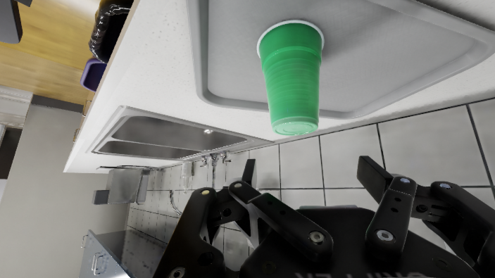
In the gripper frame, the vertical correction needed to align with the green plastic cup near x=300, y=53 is 10.0 centimetres up.
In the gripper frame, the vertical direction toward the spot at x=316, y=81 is up.
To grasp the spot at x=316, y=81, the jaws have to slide right.
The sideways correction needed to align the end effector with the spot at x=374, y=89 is 18.3 centimetres right.
